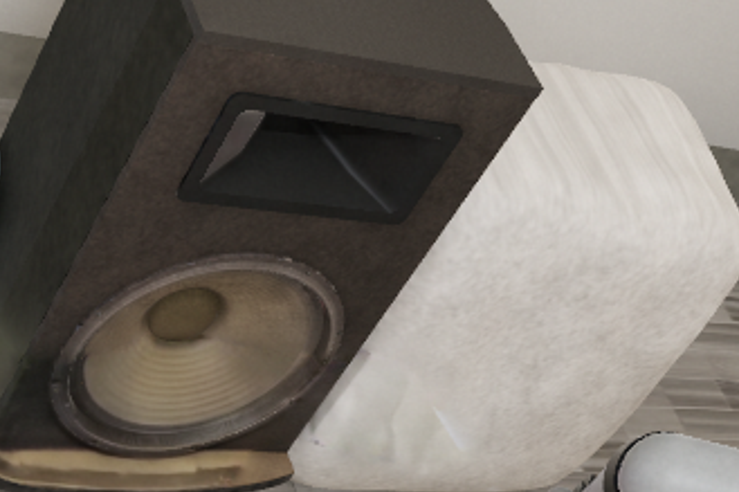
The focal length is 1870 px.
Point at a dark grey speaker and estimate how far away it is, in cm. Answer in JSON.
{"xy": [124, 207], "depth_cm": 193.0}
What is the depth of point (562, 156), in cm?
226.3
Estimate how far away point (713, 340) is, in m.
3.234
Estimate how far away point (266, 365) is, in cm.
227.2
